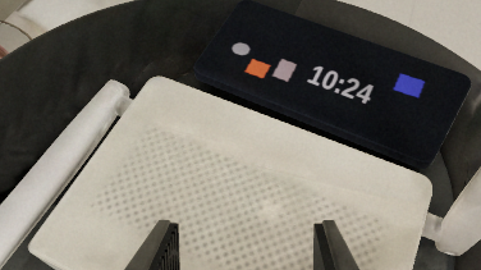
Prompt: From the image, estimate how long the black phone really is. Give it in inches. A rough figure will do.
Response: About 6 inches.

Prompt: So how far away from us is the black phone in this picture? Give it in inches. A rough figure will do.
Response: About 11 inches.

